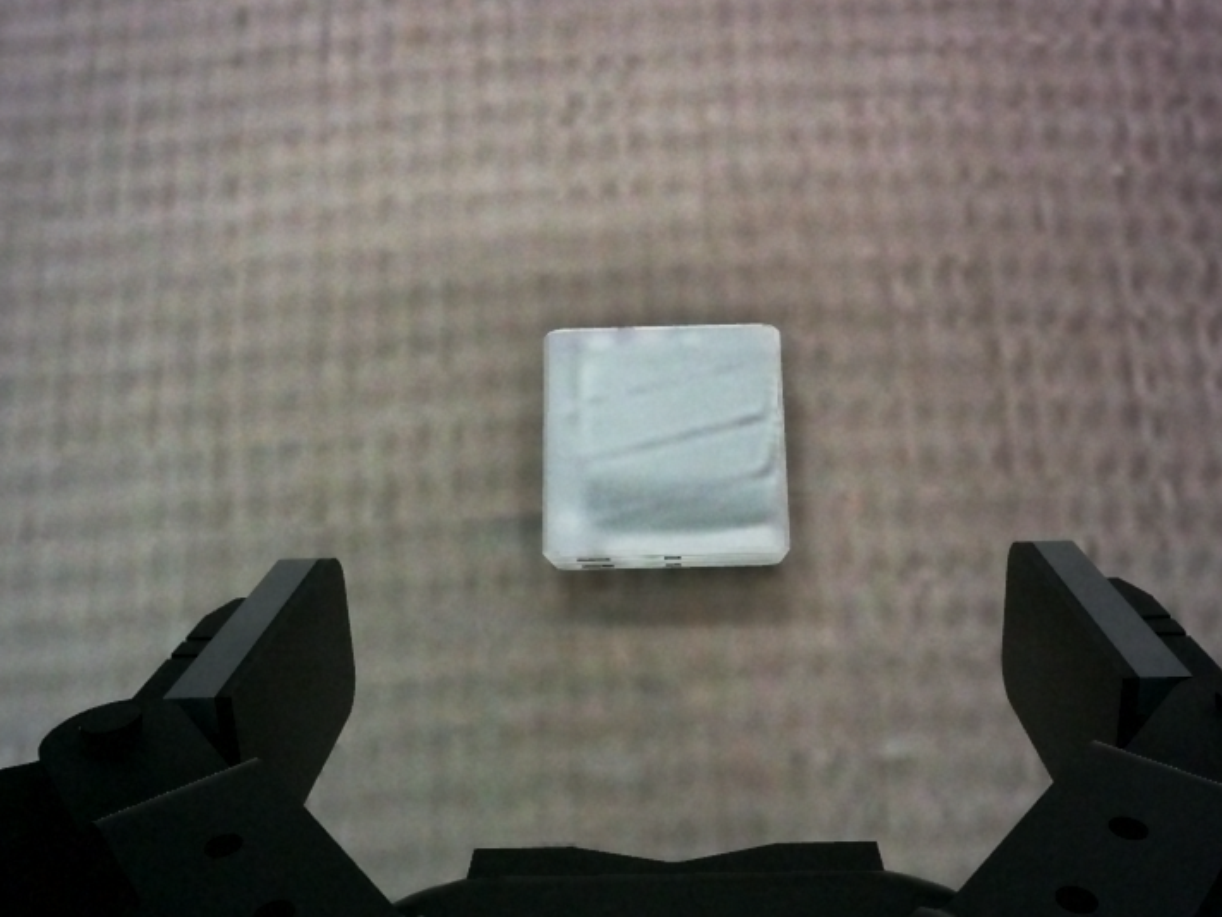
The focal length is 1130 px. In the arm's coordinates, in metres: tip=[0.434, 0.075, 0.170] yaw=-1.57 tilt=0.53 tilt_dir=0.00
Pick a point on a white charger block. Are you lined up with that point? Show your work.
White charger block: pixel (625, 467)
Spot straight below the gripper: (679, 636)
Offset right in the image ≈ -0.011 m
Offset up in the image ≈ 0.033 m
Image right, in the arm's axes = (cos(yaw), sin(yaw)) = (cos(-1.57), sin(-1.57)) = (0.001, -1.000)
Image up, in the arm's axes = (-sin(yaw), cos(yaw)) = (1.000, 0.001)
Move = offset right * image right + offset up * image up = -0.011 * (0.001, -1.000) + 0.033 * (1.000, 0.001) = (0.033, 0.011) m
Goal = tip + move = (0.434, 0.075) + (0.033, 0.011) = (0.467, 0.086) m
Distance to move = sqrt(0.033^2 + 0.011^2) = 0.035 m
Lined up (within 0.02 m)? 0.035 >= 0.02, so no
